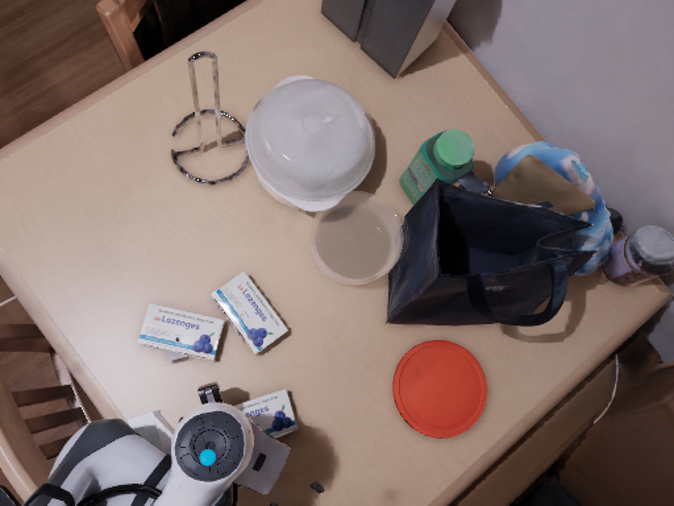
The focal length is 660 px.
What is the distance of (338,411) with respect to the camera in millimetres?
1059

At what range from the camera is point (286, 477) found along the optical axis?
1025mm

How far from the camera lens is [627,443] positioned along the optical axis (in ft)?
3.84

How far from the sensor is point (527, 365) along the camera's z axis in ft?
3.68

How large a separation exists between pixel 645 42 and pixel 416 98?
0.40 meters

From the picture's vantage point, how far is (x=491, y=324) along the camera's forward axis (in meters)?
1.13

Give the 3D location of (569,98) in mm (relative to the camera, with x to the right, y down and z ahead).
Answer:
(398, -265, 1128)

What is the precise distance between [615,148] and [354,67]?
1.561ft

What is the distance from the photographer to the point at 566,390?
44.24 inches

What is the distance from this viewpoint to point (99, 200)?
1.08 m

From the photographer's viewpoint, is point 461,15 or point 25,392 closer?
point 25,392

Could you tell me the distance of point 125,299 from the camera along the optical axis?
41.47 inches

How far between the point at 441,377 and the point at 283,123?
1.585ft

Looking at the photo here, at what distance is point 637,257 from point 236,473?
0.76 metres

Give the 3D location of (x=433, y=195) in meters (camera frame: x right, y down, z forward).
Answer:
(0.136, -0.081, 0.929)

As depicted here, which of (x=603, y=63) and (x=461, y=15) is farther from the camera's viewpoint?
(x=461, y=15)

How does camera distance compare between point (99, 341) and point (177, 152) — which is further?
point (177, 152)
